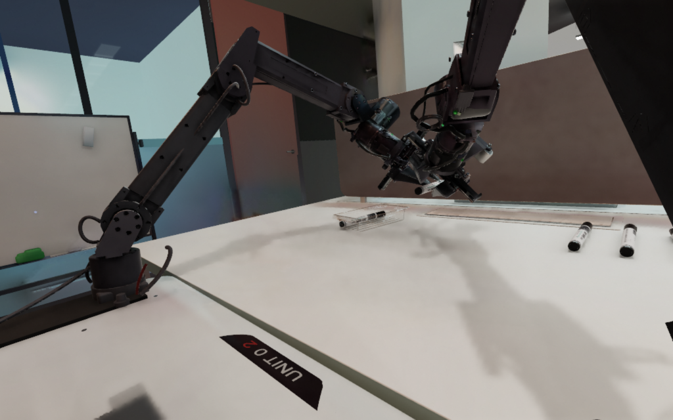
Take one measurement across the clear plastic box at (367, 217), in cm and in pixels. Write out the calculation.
Real span ≈ 17.7 cm
Endpoints: (340, 224), (410, 208)
Apparent span = √((410 - 340)² + (224 - 208)²) = 72 px
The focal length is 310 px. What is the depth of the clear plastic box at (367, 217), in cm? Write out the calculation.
Depth = focal length × real span / apparent span = 310 × 17.7 / 72 = 76.2 cm
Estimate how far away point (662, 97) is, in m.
0.098
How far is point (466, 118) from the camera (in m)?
0.434
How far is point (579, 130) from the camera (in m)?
0.670
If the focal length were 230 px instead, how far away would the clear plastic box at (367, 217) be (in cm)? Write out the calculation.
Depth = focal length × real span / apparent span = 230 × 17.7 / 72 = 56.5 cm
